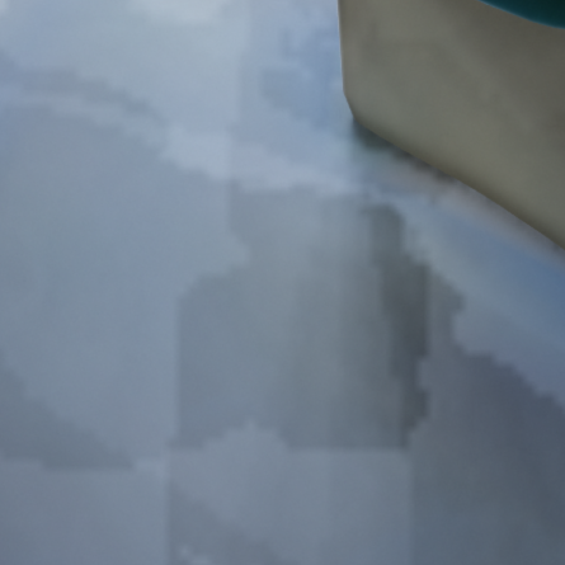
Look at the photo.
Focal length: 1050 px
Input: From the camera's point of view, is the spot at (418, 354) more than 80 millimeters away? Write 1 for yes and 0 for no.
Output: 1
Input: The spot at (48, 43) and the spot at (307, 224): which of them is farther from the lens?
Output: spot at (48, 43)
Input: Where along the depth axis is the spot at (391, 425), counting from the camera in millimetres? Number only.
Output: 142
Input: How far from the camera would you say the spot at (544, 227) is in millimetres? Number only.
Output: 171
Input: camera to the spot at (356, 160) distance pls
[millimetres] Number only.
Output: 187
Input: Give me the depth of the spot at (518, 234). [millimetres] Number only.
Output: 172
